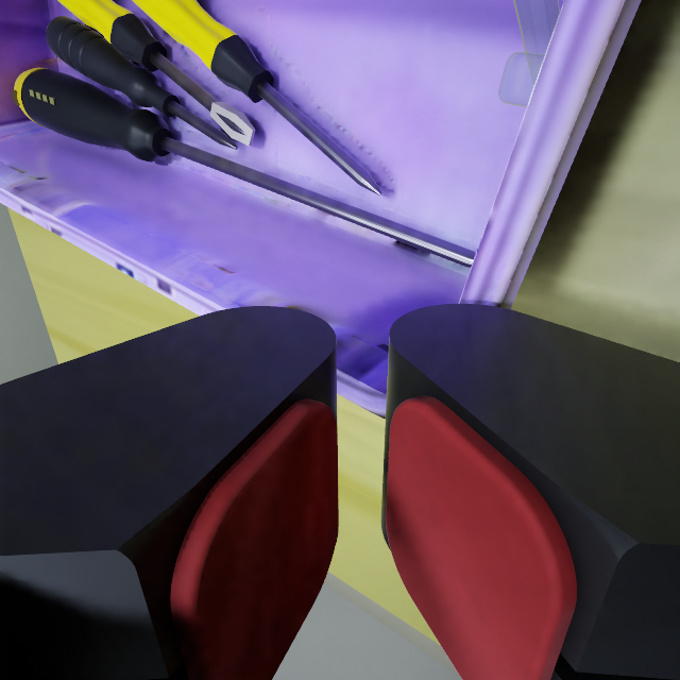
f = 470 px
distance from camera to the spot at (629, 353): 2.5 inches
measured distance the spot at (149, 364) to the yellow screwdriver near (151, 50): 7.0 inches
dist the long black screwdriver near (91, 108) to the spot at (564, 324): 8.2 inches
